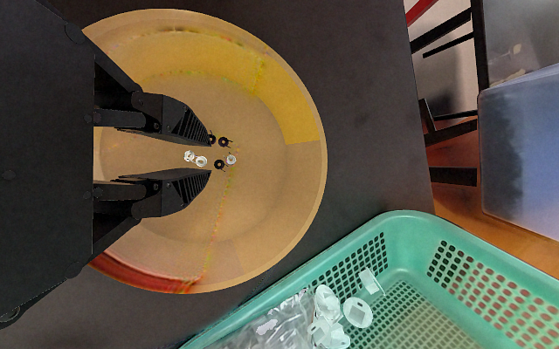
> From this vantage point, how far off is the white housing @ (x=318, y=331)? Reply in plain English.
The estimated depth of the white housing @ (x=318, y=331) from the camera is 250 millimetres.
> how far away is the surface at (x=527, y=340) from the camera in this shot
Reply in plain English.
The image puts the surface at (x=527, y=340) at a depth of 208 millimetres.
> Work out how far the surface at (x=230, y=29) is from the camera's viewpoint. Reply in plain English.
The estimated depth of the surface at (x=230, y=29) from the camera is 145 millimetres.
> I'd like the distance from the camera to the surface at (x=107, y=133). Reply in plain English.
The camera is separated from the surface at (x=107, y=133) by 163 millimetres.
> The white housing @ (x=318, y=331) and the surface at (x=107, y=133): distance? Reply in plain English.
The 3D distance between the white housing @ (x=318, y=331) and the surface at (x=107, y=133) comes to 309 millimetres.
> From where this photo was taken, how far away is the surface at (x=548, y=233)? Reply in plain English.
The distance from the camera to the surface at (x=548, y=233) comes out to 340 millimetres.
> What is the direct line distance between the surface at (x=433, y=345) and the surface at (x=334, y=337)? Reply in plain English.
The segment joining the surface at (x=433, y=345) and the surface at (x=334, y=337) has a length of 121 millimetres.
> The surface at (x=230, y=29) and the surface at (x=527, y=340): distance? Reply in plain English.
Measured in 3D, the distance from the surface at (x=230, y=29) to the surface at (x=527, y=340) is 407 millimetres.
